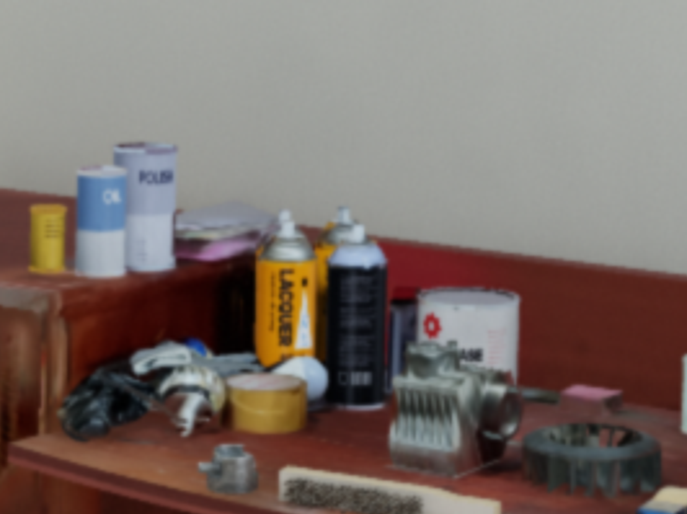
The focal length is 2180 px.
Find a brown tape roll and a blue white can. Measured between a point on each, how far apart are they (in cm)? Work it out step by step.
Brown tape roll: pixel (246, 406), depth ~ 230.0 cm
Blue white can: pixel (107, 254), depth ~ 236.8 cm
Offset across the image ~ 22.0 cm
Depth offset = 236.8 - 230.0 = 6.8 cm
Distance = sqrt(offset across the image**2 + depth offset**2) = sqrt(22.0**2 + 6.8**2) = 23.0 cm
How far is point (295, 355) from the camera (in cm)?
243.4
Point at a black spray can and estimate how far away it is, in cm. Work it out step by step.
Pixel: (362, 311)
Edge pixels: (356, 224), (356, 410)
Size in pixels = 410 - 224 = 186 px
Physical size ~ 20.5 cm
Distance from the camera = focal length * physical size / size in pixels = 2180 * 20.5 / 186 = 240.3 cm
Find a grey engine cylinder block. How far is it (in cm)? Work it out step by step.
Pixel: (445, 427)
Edge pixels: (392, 405), (521, 416)
Size in pixels = sqrt((521 - 392)**2 + (416 - 405)**2) = 129 px
Physical size ~ 13.5 cm
Distance from the camera = focal length * physical size / size in pixels = 2180 * 13.5 / 129 = 228.1 cm
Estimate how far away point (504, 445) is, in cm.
221.3
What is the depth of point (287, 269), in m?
2.427
